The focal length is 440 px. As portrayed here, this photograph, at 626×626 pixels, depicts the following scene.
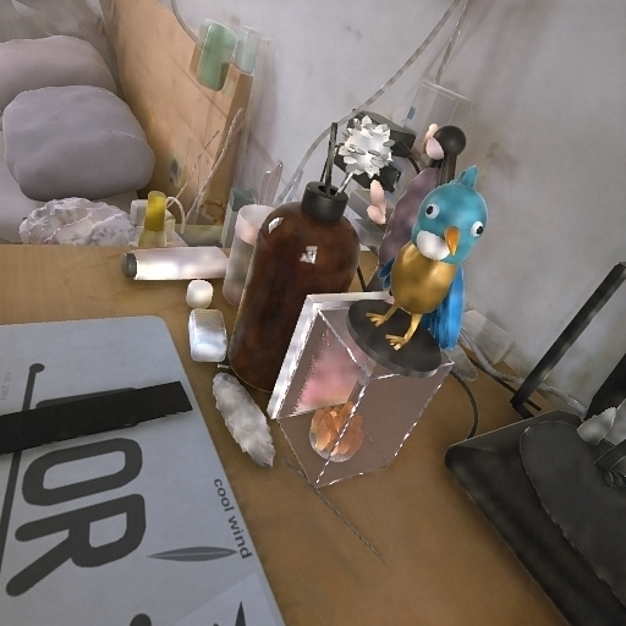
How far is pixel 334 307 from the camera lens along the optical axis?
273mm

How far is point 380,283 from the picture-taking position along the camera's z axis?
16.93 inches

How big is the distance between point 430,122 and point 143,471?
46.6 centimetres

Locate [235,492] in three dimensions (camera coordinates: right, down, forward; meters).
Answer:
(-0.047, 0.108, 0.267)

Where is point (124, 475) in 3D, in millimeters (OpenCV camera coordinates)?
(-108, 92, 252)

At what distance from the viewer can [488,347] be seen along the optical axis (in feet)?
1.49

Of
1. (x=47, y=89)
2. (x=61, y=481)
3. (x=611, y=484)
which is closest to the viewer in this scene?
(x=61, y=481)

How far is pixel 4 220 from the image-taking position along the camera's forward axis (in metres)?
0.89

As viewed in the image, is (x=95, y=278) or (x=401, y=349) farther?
(x=95, y=278)

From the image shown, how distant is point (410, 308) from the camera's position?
0.775 feet

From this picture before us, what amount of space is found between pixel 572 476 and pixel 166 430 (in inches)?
11.22

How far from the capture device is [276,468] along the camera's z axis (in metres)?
0.29

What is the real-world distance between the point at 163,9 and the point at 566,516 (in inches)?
64.44

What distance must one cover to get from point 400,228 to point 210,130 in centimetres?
79.7

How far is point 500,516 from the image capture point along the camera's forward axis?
29.0 centimetres

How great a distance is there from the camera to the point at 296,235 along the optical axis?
27.5cm

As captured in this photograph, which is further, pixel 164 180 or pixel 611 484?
pixel 164 180
